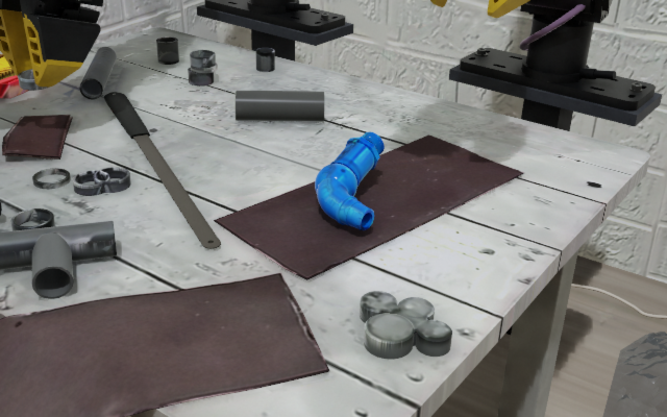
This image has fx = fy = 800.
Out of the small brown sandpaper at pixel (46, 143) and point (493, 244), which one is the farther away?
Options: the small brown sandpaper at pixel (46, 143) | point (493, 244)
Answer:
the small brown sandpaper at pixel (46, 143)
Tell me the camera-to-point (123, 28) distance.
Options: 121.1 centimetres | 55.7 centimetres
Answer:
121.1 centimetres
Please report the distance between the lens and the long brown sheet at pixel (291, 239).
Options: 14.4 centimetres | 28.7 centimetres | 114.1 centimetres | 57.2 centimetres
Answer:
57.2 centimetres
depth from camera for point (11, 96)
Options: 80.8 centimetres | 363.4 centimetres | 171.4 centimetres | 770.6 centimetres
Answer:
80.8 centimetres
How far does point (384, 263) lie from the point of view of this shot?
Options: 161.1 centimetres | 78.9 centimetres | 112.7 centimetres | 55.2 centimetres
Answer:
55.2 centimetres
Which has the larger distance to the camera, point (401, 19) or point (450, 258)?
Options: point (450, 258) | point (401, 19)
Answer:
point (401, 19)
